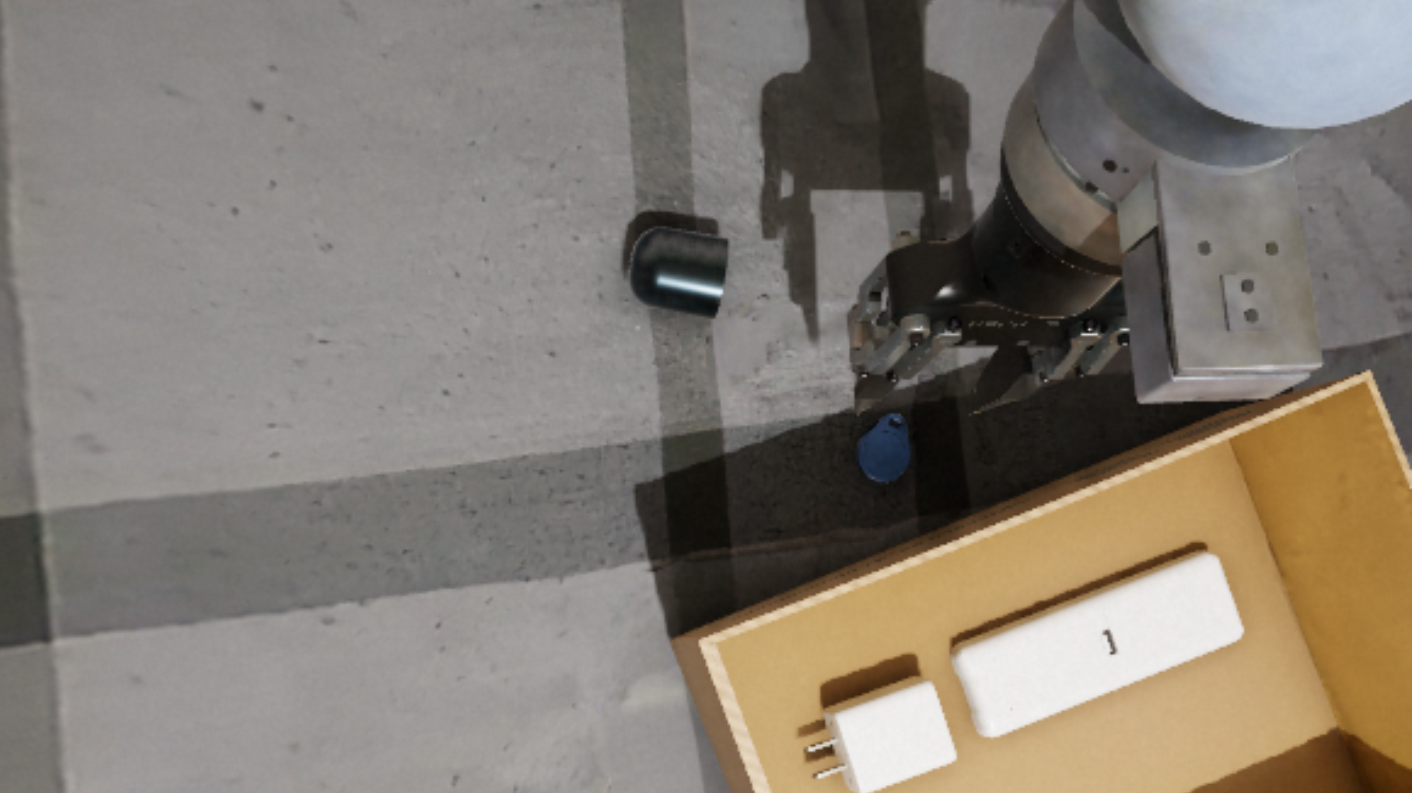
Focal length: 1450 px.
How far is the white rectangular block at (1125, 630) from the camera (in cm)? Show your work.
Real size ≈ 13.7 cm
Endpoints: (966, 694), (1229, 589)
Apparent size = sqrt((1229 - 966)^2 + (694 - 589)^2) = 283 px
Distance = focal length * real size / apparent size = 1450 * 13.7 / 283 = 70.2 cm
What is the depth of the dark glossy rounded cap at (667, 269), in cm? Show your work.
Real size ≈ 4.3 cm
Endpoints: (630, 263), (725, 279)
Apparent size = sqrt((725 - 630)^2 + (279 - 263)^2) = 96 px
Distance = focal length * real size / apparent size = 1450 * 4.3 / 96 = 64.9 cm
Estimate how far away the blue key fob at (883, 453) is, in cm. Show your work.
Real size ≈ 3.1 cm
Endpoints: (883, 418), (883, 484)
Apparent size = 484 - 418 = 66 px
Distance = focal length * real size / apparent size = 1450 * 3.1 / 66 = 68.1 cm
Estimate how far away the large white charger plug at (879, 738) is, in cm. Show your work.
Real size ≈ 5.2 cm
Endpoints: (835, 754), (944, 715)
Apparent size = sqrt((944 - 835)^2 + (754 - 715)^2) = 116 px
Distance = focal length * real size / apparent size = 1450 * 5.2 / 116 = 65.0 cm
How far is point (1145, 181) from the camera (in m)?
0.384
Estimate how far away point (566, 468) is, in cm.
66.2
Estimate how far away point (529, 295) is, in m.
0.661
